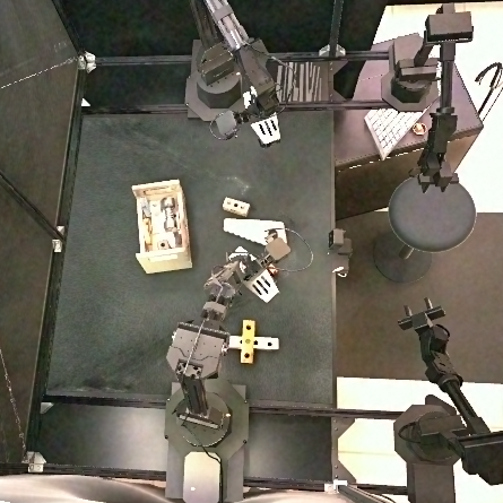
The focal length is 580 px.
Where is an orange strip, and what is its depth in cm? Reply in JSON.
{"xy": [248, 335], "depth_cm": 147.2}
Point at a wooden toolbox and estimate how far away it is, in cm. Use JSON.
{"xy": [153, 258], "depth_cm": 149.6}
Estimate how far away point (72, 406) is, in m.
1.50
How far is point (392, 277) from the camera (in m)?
2.25
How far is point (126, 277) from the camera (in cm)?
158.3
